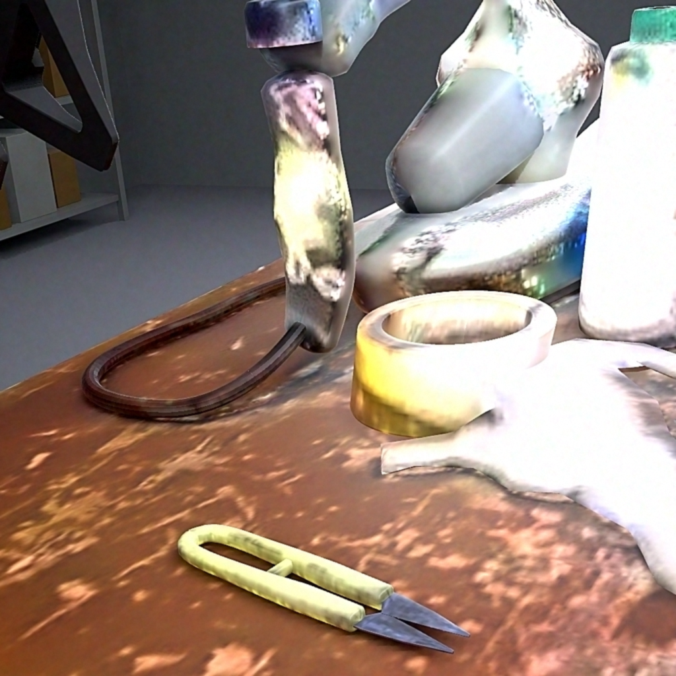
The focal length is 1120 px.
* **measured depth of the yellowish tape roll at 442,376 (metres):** 0.42
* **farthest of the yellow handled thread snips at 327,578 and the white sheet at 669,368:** white sheet
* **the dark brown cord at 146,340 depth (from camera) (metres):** 0.55
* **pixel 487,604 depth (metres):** 0.32
